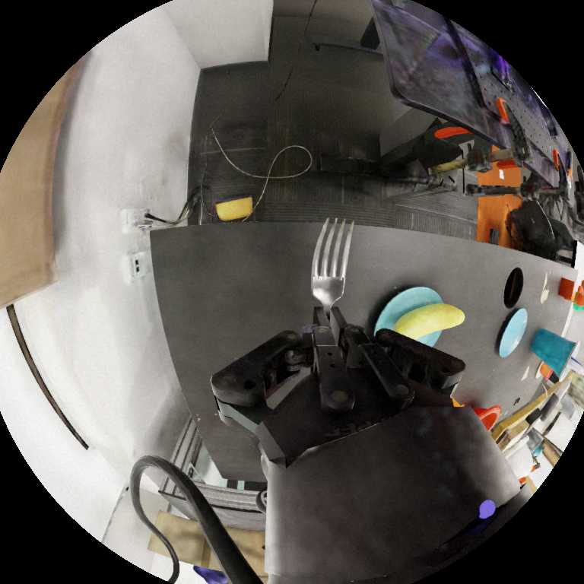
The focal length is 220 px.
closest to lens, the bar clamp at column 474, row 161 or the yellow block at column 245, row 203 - the bar clamp
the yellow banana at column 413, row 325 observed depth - 19.6 centimeters
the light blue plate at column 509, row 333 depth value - 25.0 centimeters
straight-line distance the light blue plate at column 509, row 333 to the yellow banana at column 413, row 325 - 28.6 centimeters
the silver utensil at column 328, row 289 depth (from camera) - 16.4 centimeters
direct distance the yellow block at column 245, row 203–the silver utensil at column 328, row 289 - 76.4 centimeters
